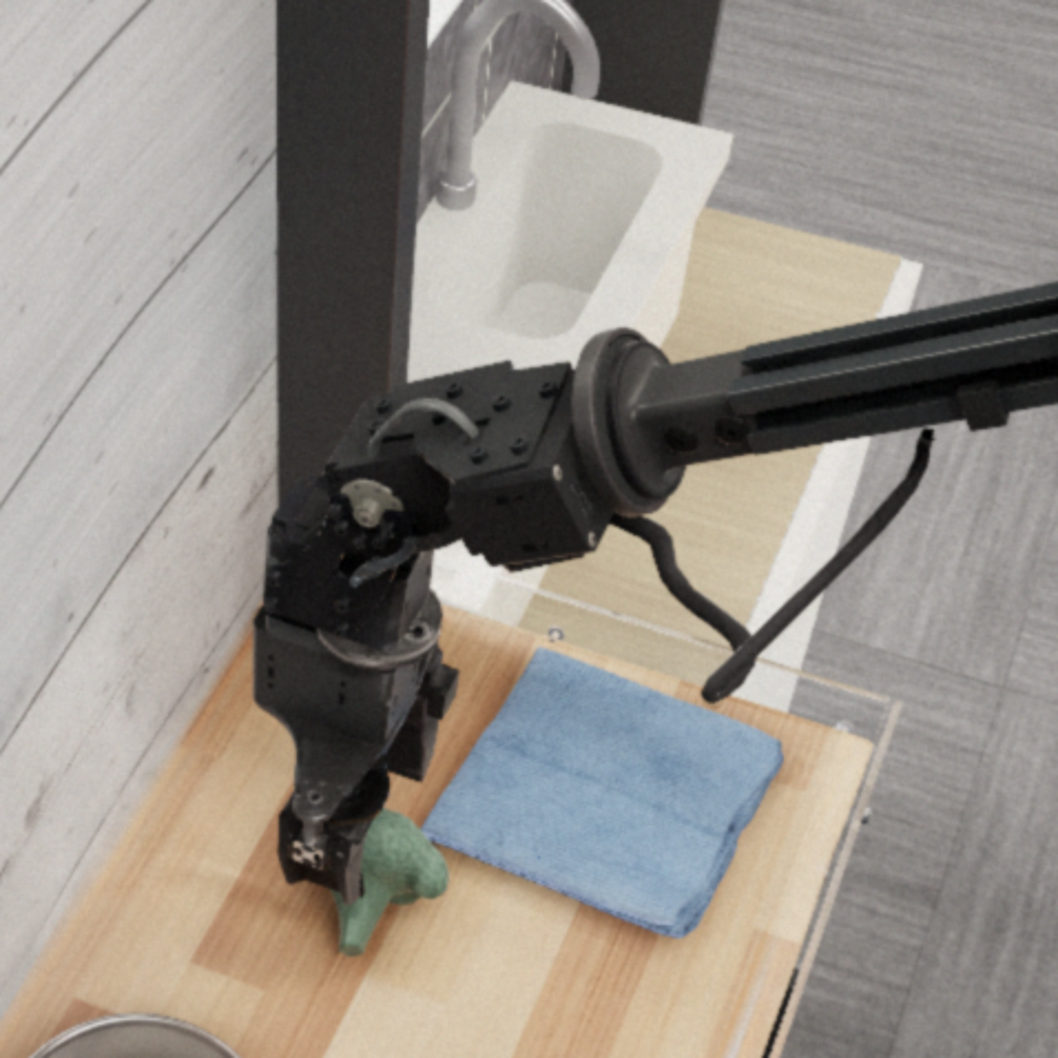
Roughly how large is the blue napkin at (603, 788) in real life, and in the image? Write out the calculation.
Actual span ≈ 10.5 cm
Edge pixels: (480, 737), (737, 843)
Span in pixels = √((737 - 480)² + (843 - 737)²) = 278 px
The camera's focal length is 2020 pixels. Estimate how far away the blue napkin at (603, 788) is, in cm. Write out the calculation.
Distance from the camera = focal length × actual span / span in pixels = 2020 × 10.5 / 278 = 76.3 cm
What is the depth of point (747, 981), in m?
0.727
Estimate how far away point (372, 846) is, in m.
0.709
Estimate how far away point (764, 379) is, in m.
0.492
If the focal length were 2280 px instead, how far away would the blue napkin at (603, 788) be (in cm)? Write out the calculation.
Distance from the camera = focal length × actual span / span in pixels = 2280 × 10.5 / 278 = 86.1 cm
